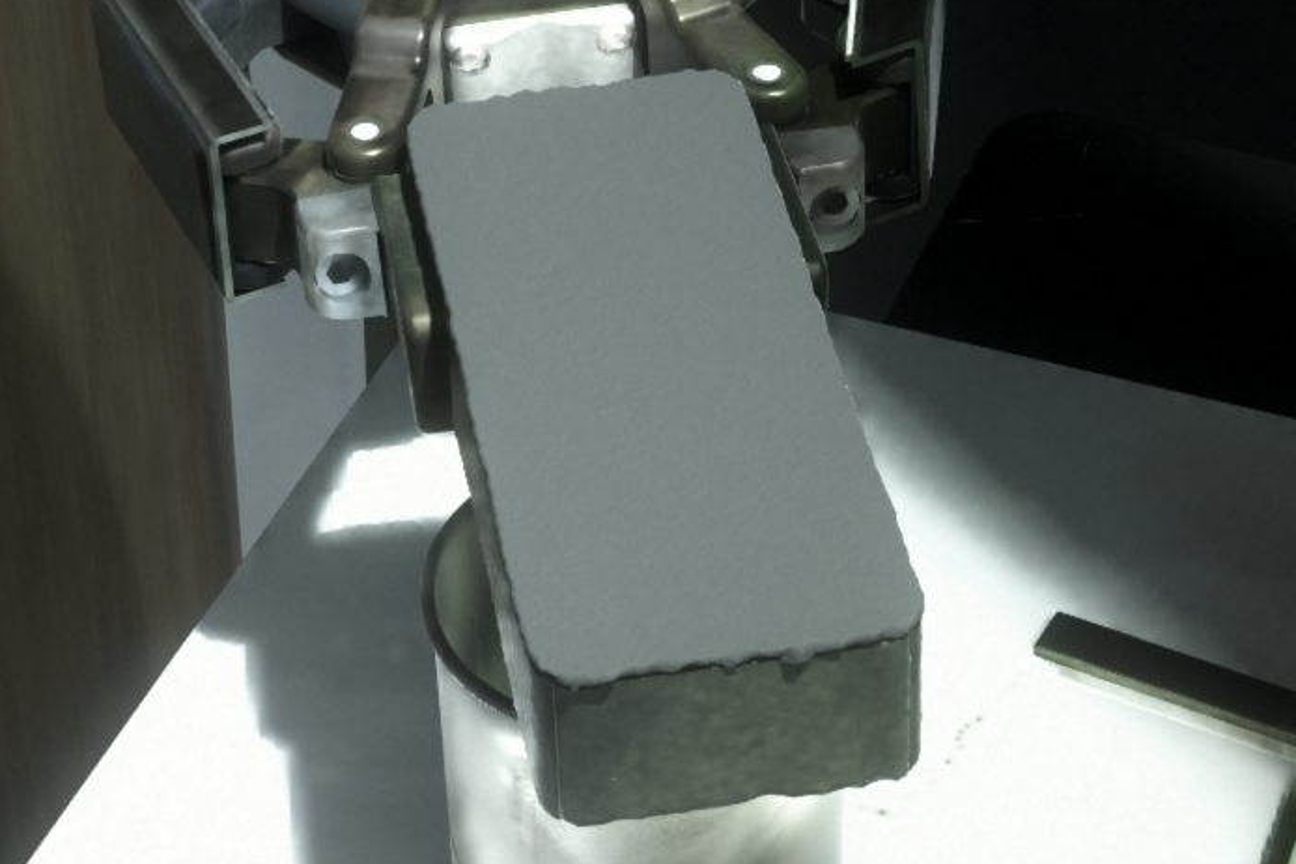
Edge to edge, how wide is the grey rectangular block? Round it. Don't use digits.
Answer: five centimetres
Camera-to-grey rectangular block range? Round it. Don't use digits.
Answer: fifty-three centimetres
